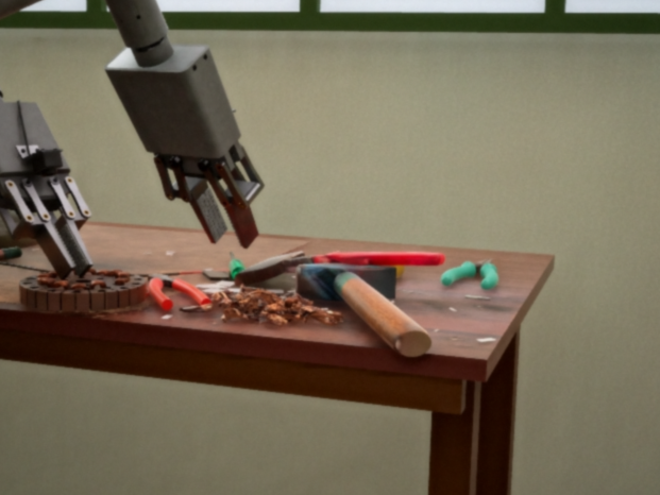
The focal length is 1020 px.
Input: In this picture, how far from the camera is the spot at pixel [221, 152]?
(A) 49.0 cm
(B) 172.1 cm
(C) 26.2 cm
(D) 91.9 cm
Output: D
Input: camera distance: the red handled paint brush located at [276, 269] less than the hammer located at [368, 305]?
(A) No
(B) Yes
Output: A
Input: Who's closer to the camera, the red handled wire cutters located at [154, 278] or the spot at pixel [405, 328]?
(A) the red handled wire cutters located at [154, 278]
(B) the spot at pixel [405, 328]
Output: B
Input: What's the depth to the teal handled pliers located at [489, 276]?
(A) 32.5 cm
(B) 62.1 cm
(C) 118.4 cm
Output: C
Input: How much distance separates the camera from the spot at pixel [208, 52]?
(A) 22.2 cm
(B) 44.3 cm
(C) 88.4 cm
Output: C
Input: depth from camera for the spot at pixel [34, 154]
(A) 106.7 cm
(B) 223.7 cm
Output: A
